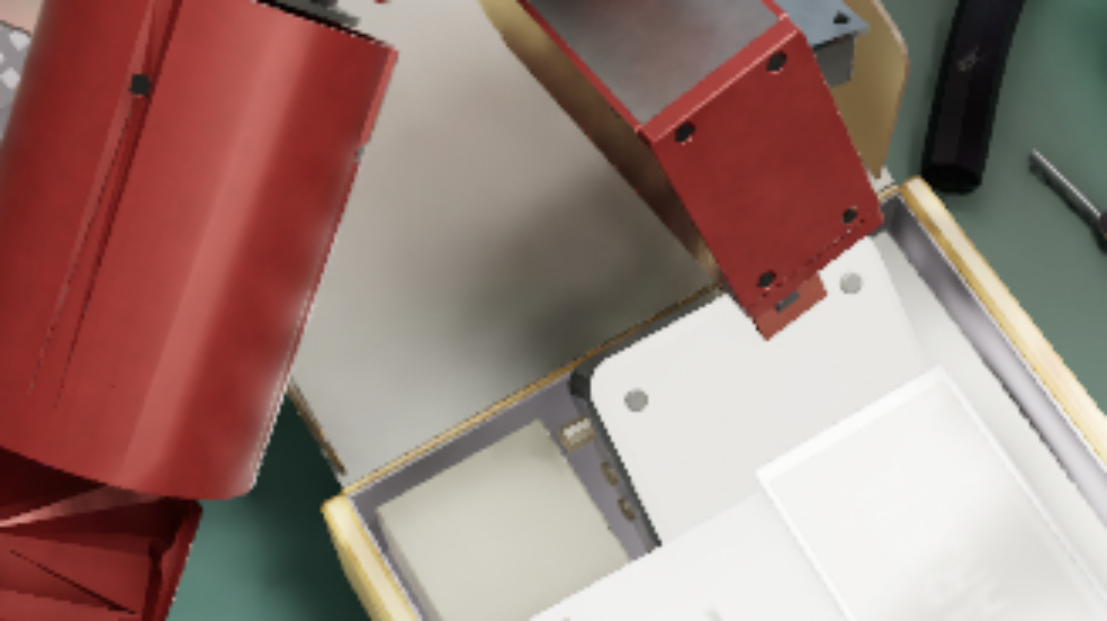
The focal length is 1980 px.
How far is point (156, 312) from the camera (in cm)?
35.9
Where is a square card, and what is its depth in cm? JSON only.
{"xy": [956, 555], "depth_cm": 59.8}
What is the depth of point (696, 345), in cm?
59.8
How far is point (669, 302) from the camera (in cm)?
62.2
